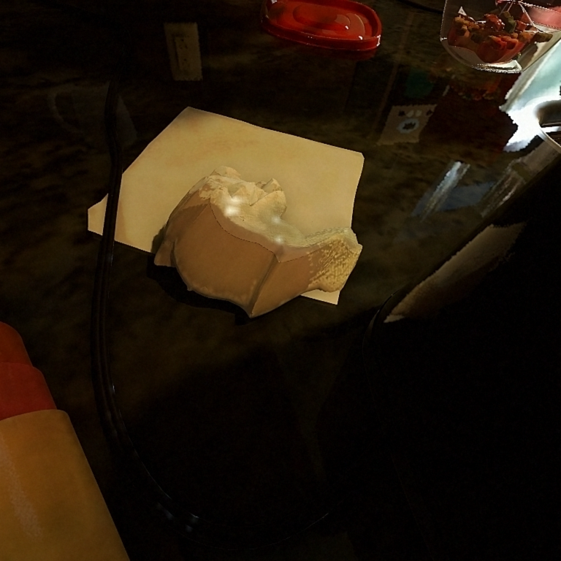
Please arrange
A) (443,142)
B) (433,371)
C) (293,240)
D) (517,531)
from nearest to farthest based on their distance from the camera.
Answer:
1. (517,531)
2. (433,371)
3. (293,240)
4. (443,142)

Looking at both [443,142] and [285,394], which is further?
[443,142]

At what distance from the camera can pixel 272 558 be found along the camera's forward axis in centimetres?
11.0

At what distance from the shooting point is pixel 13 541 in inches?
2.51

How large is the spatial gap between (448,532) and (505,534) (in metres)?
0.03

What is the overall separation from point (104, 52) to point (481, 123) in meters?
0.38

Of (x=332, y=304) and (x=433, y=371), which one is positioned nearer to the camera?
(x=433, y=371)

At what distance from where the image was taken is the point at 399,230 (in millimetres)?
208

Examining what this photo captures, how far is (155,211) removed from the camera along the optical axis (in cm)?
19.1

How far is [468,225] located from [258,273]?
0.16 m

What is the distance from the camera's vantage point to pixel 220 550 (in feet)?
0.36

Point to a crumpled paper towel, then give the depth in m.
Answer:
(189, 231), 0.153 m

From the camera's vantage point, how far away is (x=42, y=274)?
6.35 inches

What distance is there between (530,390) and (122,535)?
5.40 inches

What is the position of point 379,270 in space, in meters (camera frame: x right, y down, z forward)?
(0.061, -0.006, 0.187)

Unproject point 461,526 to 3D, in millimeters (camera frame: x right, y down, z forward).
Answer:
(55, 75, 94)

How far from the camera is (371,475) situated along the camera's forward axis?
127mm

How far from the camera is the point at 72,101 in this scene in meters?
0.25
